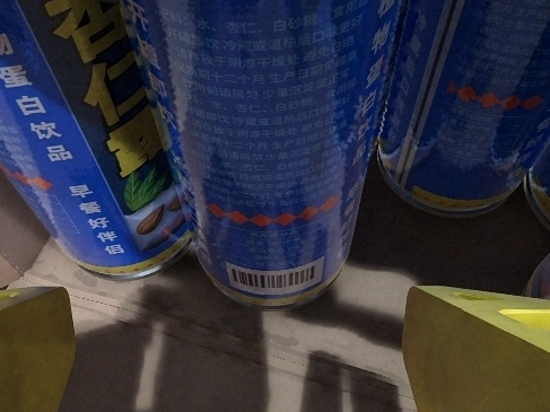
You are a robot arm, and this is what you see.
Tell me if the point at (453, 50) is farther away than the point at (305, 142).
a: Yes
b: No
a
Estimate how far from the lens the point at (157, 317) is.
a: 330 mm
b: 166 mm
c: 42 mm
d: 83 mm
b
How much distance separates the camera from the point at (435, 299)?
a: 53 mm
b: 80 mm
b
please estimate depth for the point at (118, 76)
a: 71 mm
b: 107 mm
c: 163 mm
b
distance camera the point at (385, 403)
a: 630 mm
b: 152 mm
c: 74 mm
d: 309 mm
b
